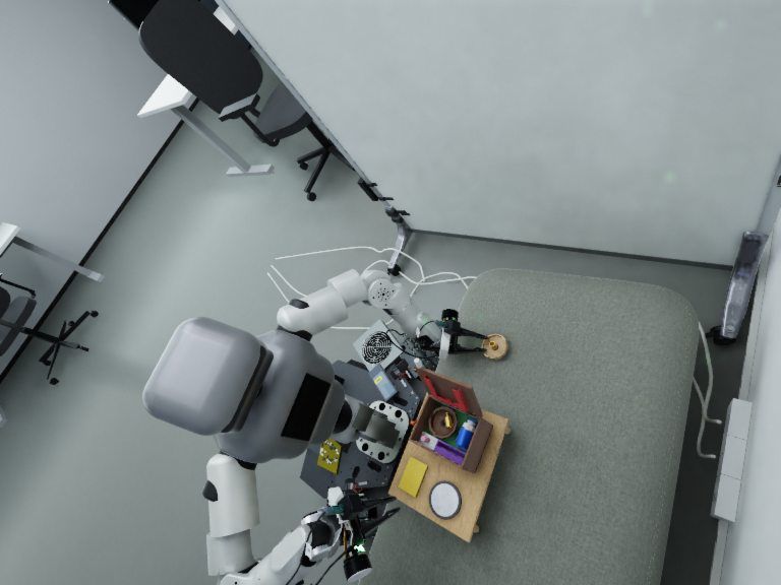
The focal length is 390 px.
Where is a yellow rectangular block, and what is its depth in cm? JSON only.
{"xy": [416, 474], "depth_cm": 87.1}
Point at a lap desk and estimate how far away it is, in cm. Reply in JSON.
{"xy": [469, 509], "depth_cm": 79.2}
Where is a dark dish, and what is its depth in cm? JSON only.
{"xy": [438, 430], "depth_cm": 86.2}
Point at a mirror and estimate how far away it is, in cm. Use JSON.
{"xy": [444, 505], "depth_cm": 81.4}
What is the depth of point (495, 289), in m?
1.11
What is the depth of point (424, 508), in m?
0.84
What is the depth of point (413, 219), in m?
1.70
